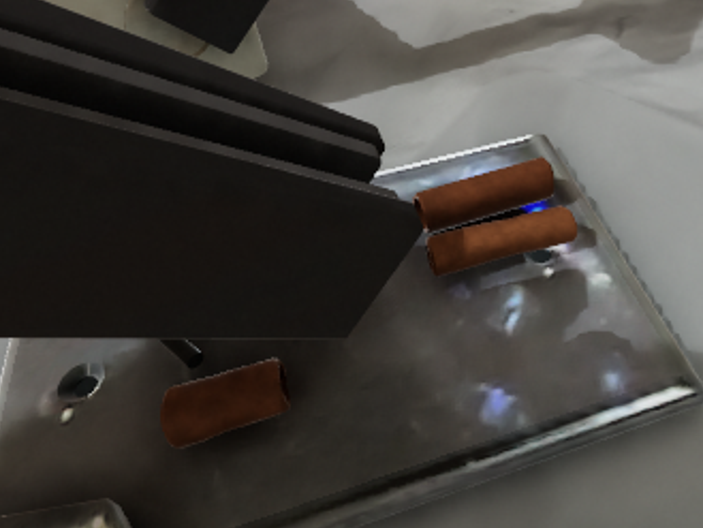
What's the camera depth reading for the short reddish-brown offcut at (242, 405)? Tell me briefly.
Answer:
Depth: 97 millimetres.
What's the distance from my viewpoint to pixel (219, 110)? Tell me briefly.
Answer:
Looks like 68 millimetres.
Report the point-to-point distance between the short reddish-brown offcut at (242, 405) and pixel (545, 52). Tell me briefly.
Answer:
It's about 124 millimetres.
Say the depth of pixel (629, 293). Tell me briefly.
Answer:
About 100 millimetres.
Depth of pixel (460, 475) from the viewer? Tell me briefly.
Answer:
That's 90 millimetres.
